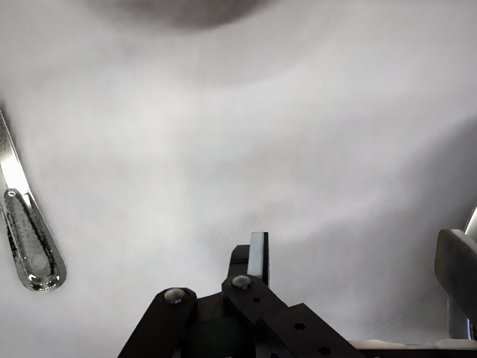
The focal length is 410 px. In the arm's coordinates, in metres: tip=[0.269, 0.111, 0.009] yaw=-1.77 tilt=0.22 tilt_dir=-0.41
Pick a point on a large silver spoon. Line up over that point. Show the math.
Large silver spoon: at (20, 200)
Where the gripper would land: (315, 213)
Gap right in the image ~ -0.175 m
Gap up in the image ~ 0.013 m
Image right, in the arm's axes = (cos(yaw), sin(yaw)) = (cos(-1.77), sin(-1.77)) = (-0.198, -0.980)
Image up, in the arm's axes = (-sin(yaw), cos(yaw)) = (0.980, -0.198)
Move = gap right * image right + gap up * image up = -0.175 * (-0.198, -0.980) + 0.013 * (0.980, -0.198) = (0.047, 0.169) m
New position = tip + move = (0.269, 0.111) + (0.047, 0.169) = (0.316, 0.280) m
Length of the move = sqrt(0.047**2 + 0.169**2) = 0.175 m
Lined up already (within 0.02 m)? 0.175 >= 0.02, so no
